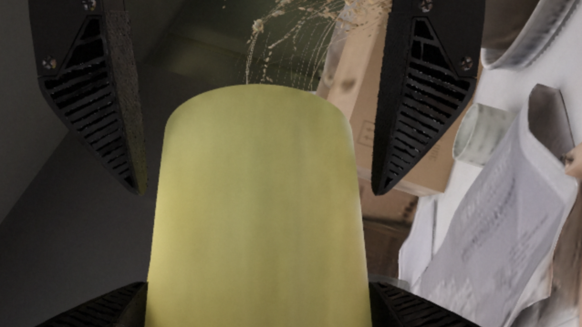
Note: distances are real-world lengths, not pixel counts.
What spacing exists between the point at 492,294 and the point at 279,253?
431mm

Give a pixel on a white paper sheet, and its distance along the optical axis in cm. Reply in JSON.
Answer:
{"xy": [419, 237], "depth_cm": 90.0}

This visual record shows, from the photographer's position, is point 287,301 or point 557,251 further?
point 557,251

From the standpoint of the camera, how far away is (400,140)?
6.63 inches

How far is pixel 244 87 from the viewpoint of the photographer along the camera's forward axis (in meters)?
0.152

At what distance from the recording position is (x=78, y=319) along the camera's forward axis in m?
0.127

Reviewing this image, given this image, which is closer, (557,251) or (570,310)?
(570,310)

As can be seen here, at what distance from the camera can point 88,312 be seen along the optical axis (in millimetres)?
130

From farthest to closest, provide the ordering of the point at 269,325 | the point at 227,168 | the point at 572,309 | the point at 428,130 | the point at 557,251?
the point at 557,251 → the point at 572,309 → the point at 428,130 → the point at 227,168 → the point at 269,325

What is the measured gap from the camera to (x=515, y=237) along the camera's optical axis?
0.466m

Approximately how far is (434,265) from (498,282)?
0.181 metres

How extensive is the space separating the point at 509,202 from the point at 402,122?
14.72 inches

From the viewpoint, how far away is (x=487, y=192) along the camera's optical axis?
523mm

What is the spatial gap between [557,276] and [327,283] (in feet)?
1.103

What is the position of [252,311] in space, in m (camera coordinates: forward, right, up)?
(0.119, -0.011, -0.041)

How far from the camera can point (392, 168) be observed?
0.551ft

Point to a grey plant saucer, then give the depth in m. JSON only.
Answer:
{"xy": [528, 48], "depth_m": 0.586}

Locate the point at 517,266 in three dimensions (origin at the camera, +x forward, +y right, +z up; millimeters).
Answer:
(445, 225, -103)

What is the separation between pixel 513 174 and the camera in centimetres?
47.1
